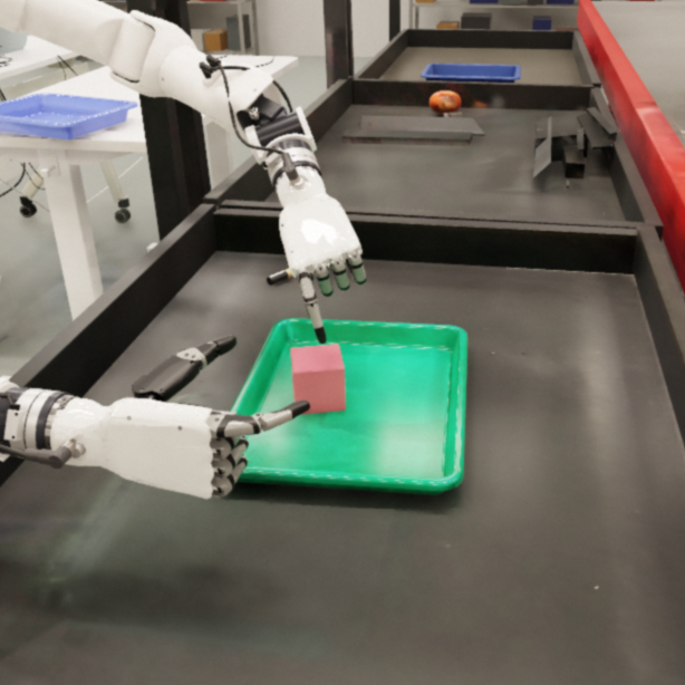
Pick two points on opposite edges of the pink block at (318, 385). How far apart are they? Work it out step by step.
Physical span ~ 8.0 cm
Edges: (315, 346), (321, 412)
Span in pixels = sqrt((321 - 315)**2 + (412 - 346)**2) = 66 px
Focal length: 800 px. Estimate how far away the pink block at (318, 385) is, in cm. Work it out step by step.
Distance = focal length * physical span / span in pixels = 800 * 8.0 / 66 = 97.0 cm
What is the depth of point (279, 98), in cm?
102.9
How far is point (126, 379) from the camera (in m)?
1.009
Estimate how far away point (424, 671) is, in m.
0.618
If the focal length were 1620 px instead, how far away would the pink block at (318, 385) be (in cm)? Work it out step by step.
Distance = focal length * physical span / span in pixels = 1620 * 8.0 / 66 = 196.4 cm
